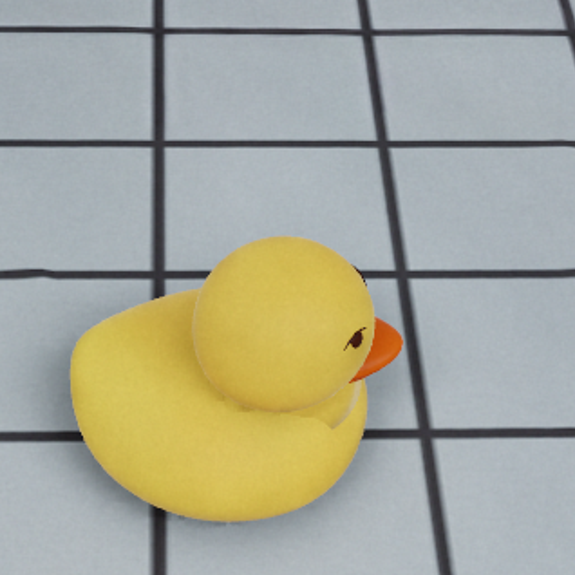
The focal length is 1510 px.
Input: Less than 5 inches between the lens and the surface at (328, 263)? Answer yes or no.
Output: No
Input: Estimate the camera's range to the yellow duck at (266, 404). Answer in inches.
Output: 9.3 inches
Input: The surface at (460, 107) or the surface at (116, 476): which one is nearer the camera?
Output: The surface at (116, 476)
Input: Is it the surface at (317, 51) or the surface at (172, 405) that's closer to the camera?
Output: The surface at (172, 405)
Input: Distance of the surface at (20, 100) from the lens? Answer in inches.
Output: 12.9 inches
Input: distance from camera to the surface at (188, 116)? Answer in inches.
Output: 12.8 inches
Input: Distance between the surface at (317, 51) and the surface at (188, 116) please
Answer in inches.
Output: 1.4 inches
